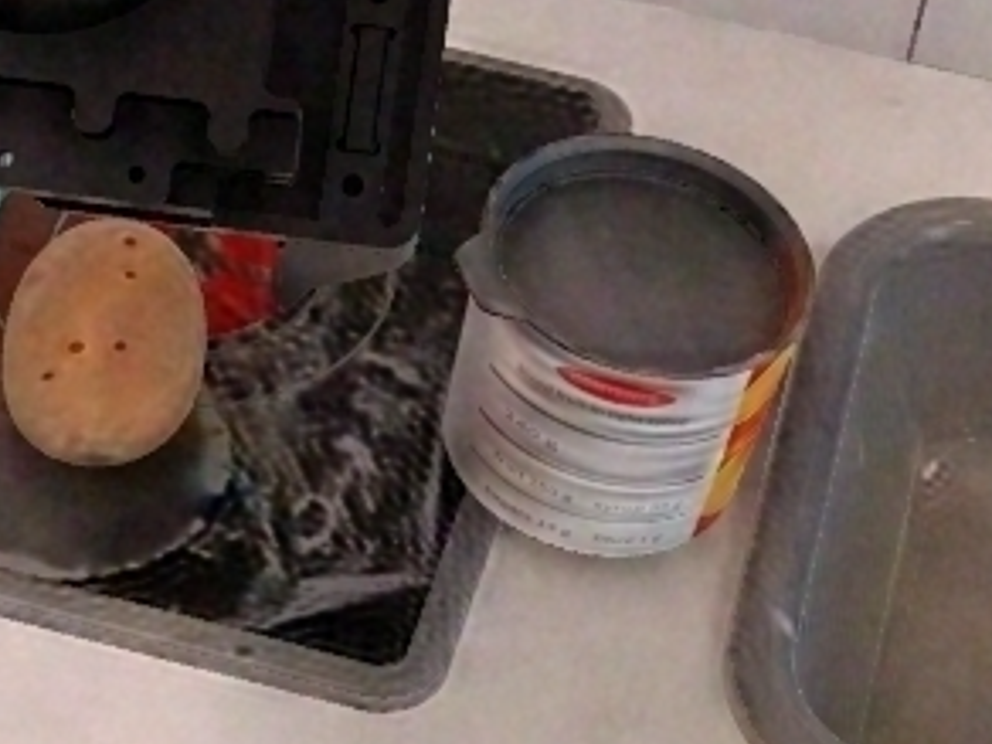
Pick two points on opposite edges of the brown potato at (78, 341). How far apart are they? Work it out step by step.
Actual size ~ 4.1 cm
Opposite edges: (4, 341), (207, 341)
Size in the image = 207 - 4 = 203 px
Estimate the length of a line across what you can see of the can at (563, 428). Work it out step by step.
Actual size ~ 6.1 cm
Opposite edges: (445, 410), (747, 458)
Size in the image = sqrt((747 - 445)**2 + (458 - 410)**2) = 306 px
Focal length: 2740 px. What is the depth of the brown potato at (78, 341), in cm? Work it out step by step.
Distance from the camera = focal length * actual size / size in the image = 2740 * 4.1 / 203 = 55.3 cm
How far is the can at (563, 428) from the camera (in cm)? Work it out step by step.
Distance from the camera = focal length * actual size / size in the image = 2740 * 6.1 / 306 = 54.6 cm
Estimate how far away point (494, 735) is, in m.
0.52
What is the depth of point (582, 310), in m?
0.52
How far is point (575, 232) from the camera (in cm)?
53.7
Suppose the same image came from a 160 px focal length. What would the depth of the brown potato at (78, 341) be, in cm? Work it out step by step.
Distance from the camera = focal length * actual size / size in the image = 160 * 4.1 / 203 = 3.2 cm
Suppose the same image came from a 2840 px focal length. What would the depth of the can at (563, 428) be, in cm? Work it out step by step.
Distance from the camera = focal length * actual size / size in the image = 2840 * 6.1 / 306 = 56.6 cm
